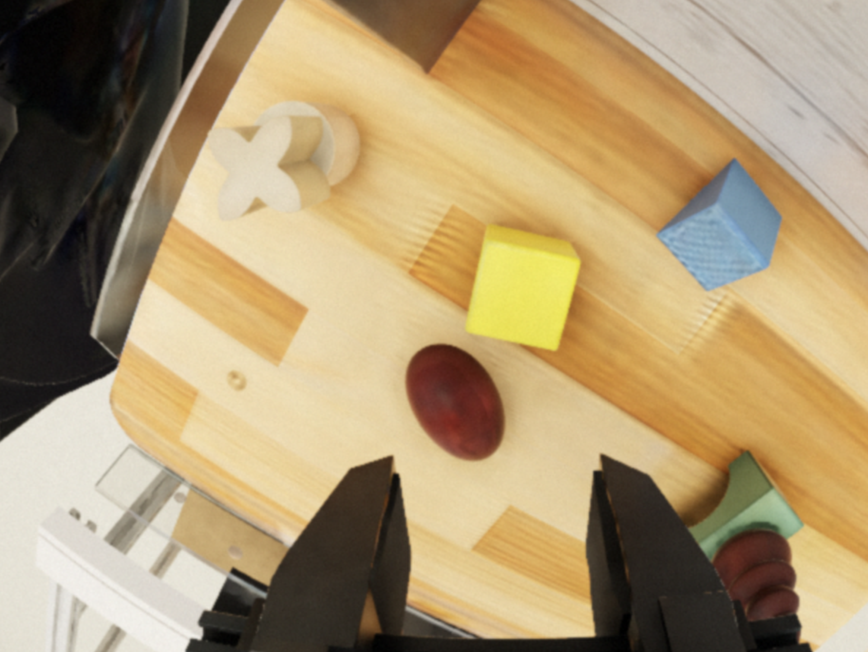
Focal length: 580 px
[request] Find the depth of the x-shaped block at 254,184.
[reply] 13.3 centimetres.
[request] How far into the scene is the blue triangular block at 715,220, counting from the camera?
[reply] 17.4 centimetres.
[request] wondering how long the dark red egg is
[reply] 4.8 centimetres.
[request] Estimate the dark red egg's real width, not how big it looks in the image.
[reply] 3.1 centimetres.
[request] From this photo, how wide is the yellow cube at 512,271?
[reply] 2.9 centimetres.
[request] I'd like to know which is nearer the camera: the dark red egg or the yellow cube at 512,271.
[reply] The yellow cube.
